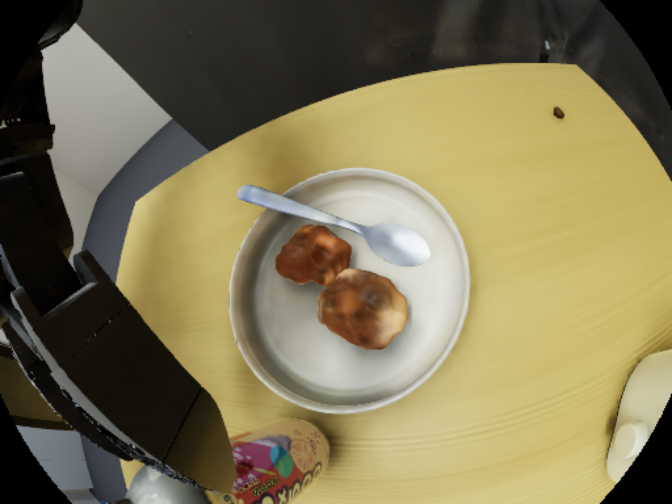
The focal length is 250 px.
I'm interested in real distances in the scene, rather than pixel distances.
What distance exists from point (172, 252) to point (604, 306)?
0.540 meters

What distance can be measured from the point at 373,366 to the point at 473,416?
0.094m

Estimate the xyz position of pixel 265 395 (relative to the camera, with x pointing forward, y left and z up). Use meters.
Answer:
(0.209, 0.068, -0.139)

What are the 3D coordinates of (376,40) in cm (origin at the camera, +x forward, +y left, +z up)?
(70.9, -15.2, 80.7)

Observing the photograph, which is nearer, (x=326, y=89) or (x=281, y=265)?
(x=281, y=265)

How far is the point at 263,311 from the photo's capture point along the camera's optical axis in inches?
9.28

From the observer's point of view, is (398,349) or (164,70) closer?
(398,349)

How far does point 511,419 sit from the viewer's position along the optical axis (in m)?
0.133

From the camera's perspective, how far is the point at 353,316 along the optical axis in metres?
0.175

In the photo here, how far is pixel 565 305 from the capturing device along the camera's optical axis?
147 mm

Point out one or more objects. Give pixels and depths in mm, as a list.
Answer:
- silver spoon (400, 243): 211 mm

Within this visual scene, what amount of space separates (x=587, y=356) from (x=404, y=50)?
107.8 cm

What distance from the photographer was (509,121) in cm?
22.2

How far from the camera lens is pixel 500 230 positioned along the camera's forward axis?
0.627 feet

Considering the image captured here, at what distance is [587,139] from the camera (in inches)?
6.94

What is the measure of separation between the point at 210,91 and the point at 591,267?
1303mm

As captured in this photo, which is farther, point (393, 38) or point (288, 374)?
point (393, 38)

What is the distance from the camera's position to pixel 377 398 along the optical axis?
0.550 ft
